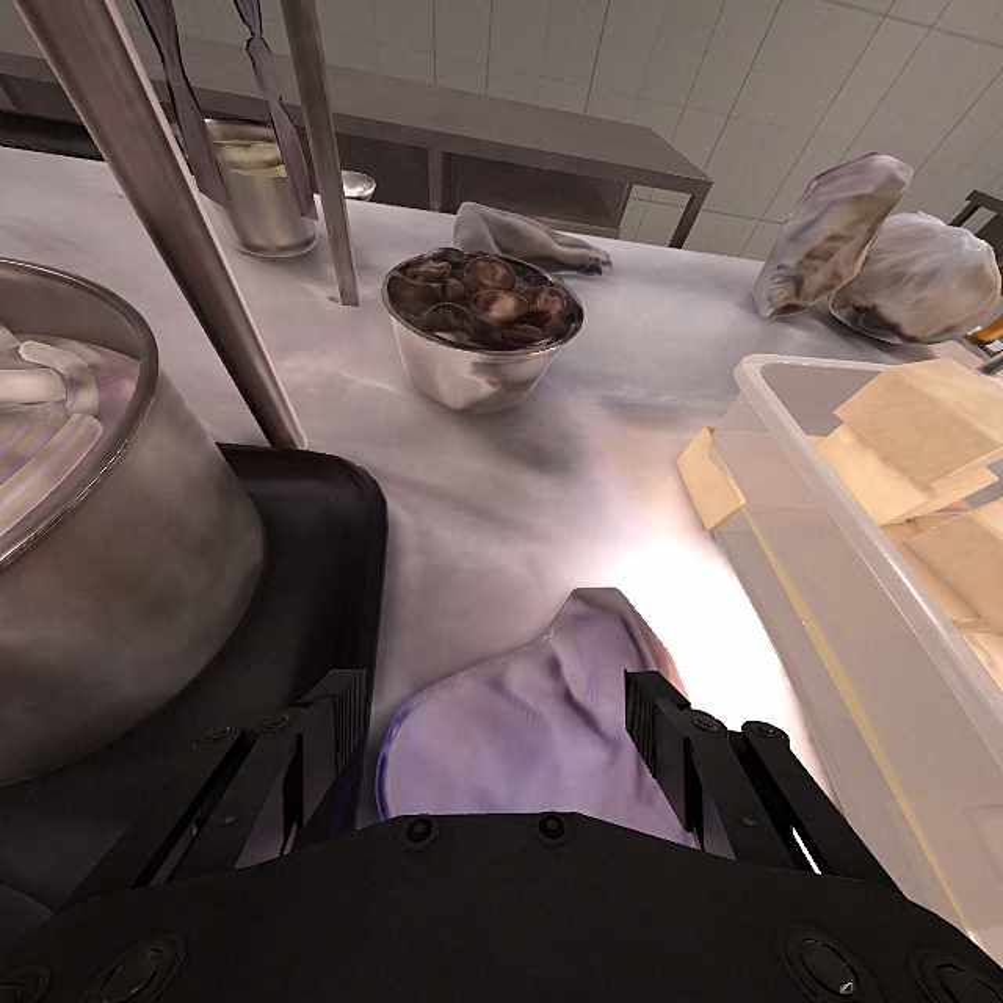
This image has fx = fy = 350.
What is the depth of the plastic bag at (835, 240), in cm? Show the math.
Actual span ≈ 12.6 cm
Edges: (789, 214), (865, 258)
Apparent span = √((865 - 789)² + (258 - 214)²) = 88 px
Distance from the camera = focal length × actual span / apparent span = 350 × 12.6 / 88 = 50.1 cm
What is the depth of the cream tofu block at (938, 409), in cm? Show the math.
Actual span ≈ 8.5 cm
Edges: (893, 463), (971, 371)
Apparent span = √((971 - 893)² + (463 - 371)²) = 121 px
Distance from the camera = focal length × actual span / apparent span = 350 × 8.5 / 121 = 24.6 cm
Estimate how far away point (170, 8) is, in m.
0.164
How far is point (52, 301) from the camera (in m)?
0.153
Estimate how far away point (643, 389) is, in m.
0.405
